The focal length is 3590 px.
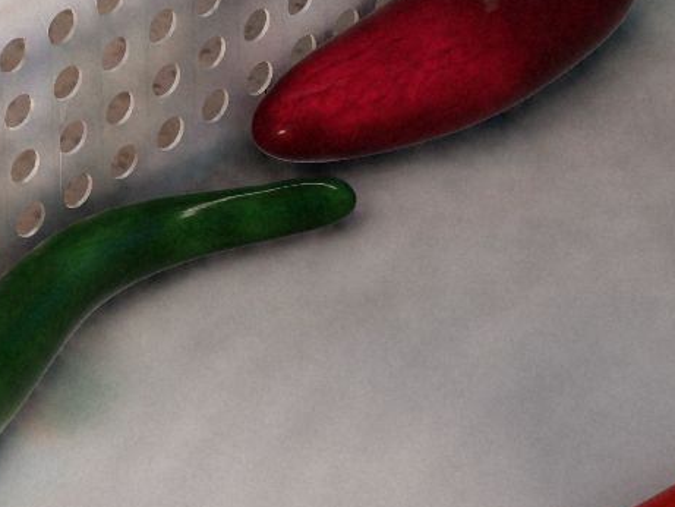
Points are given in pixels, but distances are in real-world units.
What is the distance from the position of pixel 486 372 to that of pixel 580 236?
52 mm

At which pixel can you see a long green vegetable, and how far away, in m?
[131,242], 0.815 m

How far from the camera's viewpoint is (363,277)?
829 millimetres

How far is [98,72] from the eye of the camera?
2.646 feet

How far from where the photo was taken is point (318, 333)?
0.81 meters

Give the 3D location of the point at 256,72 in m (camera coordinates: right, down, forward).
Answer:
(-0.020, -0.045, 0.893)

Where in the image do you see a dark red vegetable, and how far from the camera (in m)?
(524, 28), 0.854 m

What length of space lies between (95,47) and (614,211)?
132 mm

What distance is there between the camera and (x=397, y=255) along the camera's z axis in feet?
2.74

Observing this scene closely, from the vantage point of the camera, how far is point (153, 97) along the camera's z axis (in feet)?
2.71

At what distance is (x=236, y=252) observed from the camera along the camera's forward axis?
835 millimetres

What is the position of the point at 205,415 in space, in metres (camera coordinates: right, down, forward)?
(-0.029, 0.036, 0.793)

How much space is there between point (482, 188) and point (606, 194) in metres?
0.03

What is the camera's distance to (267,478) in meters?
0.78

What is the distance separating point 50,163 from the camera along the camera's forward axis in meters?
0.81
